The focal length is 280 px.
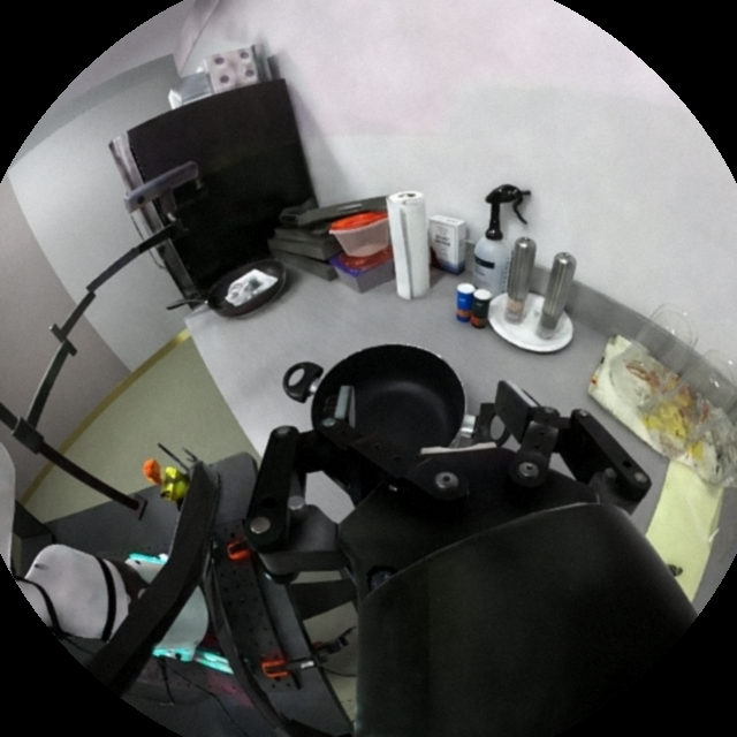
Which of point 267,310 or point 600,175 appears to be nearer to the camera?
point 600,175

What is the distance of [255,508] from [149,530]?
0.605 metres

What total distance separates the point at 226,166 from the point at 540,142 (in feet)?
3.354

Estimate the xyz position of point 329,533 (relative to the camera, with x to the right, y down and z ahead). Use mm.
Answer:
(-11, 46, 70)

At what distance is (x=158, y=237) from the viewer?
0.450 meters

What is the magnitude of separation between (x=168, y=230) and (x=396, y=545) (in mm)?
674

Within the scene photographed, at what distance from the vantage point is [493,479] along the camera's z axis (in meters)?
0.080

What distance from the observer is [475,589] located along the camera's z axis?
0.099 ft

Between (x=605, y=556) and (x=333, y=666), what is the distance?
1.480 m

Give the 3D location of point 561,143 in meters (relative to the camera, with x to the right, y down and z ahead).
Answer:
(0.413, -0.482, 0.370)

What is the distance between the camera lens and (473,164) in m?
0.569

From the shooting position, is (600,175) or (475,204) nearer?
(600,175)

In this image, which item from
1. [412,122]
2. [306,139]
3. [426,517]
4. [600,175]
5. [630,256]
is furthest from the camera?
[306,139]

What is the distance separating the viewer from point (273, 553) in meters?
0.061

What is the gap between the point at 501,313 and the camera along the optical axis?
0.660m

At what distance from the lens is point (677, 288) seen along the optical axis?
0.338 meters

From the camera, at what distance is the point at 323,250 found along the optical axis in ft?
2.726

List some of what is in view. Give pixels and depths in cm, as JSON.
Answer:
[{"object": "red lid food container", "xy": [358, 243], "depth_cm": 71.6}, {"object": "stained cloth", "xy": [636, 426], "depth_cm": 38.7}, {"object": "paper towel roll", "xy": [415, 268], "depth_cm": 69.3}, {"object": "spray bottle", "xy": [499, 265], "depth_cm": 62.8}, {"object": "dotted carton", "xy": [243, 73], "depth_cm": 57.6}, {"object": "fridge door", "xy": [179, 275], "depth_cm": 88.6}]
